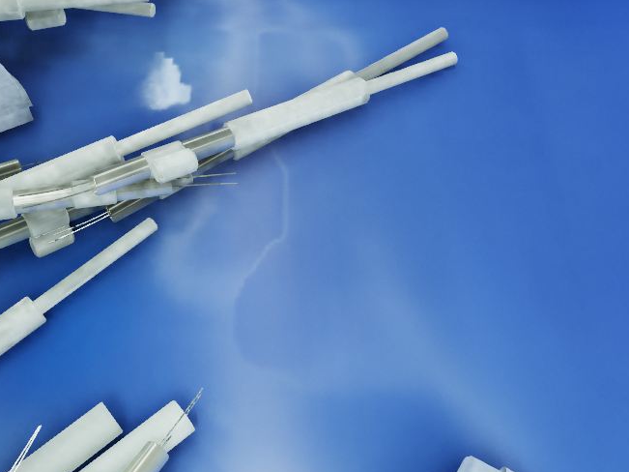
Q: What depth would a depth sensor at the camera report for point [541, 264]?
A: 114 mm
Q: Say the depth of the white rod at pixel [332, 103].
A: 121 mm
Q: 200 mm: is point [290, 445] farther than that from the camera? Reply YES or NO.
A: NO
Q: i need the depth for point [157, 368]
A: 105 mm
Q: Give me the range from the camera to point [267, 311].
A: 110 mm
